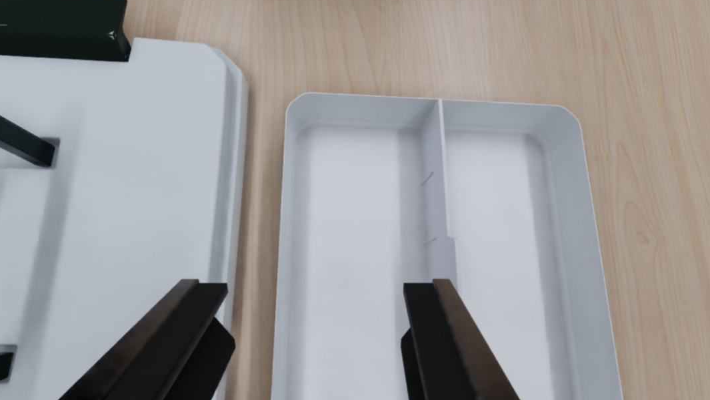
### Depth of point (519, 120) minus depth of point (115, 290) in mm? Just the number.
49

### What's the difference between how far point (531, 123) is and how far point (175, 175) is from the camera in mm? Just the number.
37

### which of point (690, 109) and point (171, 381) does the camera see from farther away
point (690, 109)

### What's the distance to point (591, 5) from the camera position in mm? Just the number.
266

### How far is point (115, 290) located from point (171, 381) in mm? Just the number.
124

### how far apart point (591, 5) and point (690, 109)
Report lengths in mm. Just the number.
99

